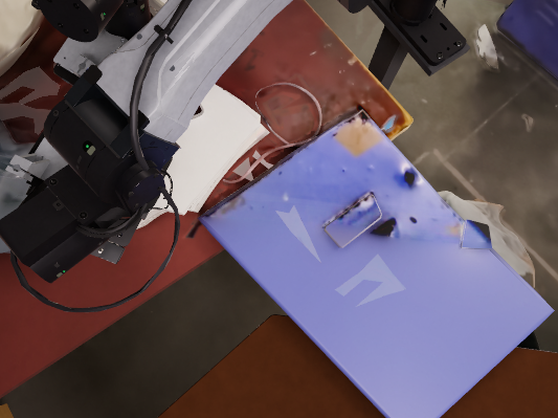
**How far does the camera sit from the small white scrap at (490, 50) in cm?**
177.7 centimetres.

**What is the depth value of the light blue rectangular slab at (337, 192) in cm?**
55.2 centimetres.

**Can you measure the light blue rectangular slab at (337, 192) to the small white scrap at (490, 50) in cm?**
165.4 centimetres.

